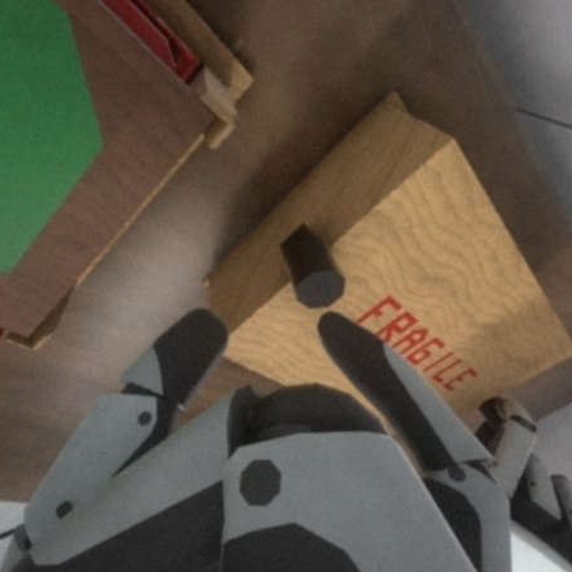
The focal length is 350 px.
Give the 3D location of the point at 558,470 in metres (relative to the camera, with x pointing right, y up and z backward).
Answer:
(0.378, -0.256, -0.487)

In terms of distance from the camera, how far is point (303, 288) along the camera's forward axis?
0.139 metres

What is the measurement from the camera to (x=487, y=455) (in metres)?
0.077

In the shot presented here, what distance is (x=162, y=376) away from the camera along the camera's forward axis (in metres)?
0.090

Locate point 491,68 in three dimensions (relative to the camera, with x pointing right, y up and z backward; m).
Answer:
(0.114, 0.121, -0.194)

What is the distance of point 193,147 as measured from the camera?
0.598 ft

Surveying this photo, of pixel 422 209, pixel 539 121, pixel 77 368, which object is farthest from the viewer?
pixel 539 121

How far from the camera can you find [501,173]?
23.9 cm

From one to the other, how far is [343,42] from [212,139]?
0.102 metres

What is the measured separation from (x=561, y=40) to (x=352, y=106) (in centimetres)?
15.2

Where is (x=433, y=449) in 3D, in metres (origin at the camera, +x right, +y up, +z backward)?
(0.033, -0.037, -0.079)

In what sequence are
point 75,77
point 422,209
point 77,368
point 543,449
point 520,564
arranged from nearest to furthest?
point 75,77 < point 422,209 < point 520,564 < point 77,368 < point 543,449

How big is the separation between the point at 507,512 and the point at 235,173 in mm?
188

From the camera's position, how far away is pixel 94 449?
8.1 centimetres

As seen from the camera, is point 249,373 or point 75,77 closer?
point 75,77

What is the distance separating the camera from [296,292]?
14.3 cm

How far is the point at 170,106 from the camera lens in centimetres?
11.3

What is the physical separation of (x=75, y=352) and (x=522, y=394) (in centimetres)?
52.1

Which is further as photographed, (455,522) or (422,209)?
(422,209)

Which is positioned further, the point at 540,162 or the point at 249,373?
the point at 249,373

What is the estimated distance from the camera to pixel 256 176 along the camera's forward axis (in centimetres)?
20.6

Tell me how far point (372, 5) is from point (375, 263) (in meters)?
0.122

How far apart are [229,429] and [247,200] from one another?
0.640 ft
